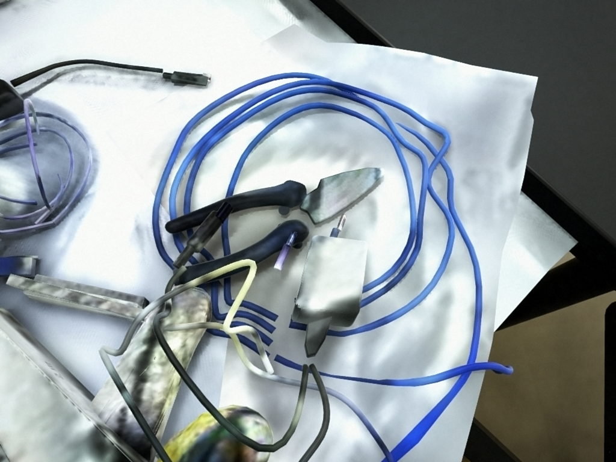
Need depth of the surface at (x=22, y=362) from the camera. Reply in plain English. In this image, the depth of the surface at (x=22, y=362) is roughly 24.2 centimetres.
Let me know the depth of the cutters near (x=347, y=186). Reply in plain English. The distance from the camera to the cutters near (x=347, y=186) comes out to 33.5 centimetres.
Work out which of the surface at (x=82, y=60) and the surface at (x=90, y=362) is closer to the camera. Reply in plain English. Comparing the surface at (x=82, y=60) with the surface at (x=90, y=362), the nearer to the camera is the surface at (x=90, y=362).
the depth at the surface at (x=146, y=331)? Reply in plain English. The range from the camera to the surface at (x=146, y=331) is 26.3 centimetres.
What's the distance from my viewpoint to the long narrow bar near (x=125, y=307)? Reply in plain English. Relative to the camera, the long narrow bar near (x=125, y=307) sits at a depth of 27.4 centimetres.
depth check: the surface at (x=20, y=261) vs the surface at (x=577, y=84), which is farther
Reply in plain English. Comparing how far the surface at (x=20, y=261) and the surface at (x=577, y=84) are from the camera, the farther is the surface at (x=577, y=84).
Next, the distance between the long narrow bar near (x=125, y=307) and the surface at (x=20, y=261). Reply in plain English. The distance separating the long narrow bar near (x=125, y=307) and the surface at (x=20, y=261) is roughly 8.6 centimetres.
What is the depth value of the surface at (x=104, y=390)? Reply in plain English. The distance between the lens and the surface at (x=104, y=390) is 25.4 centimetres.
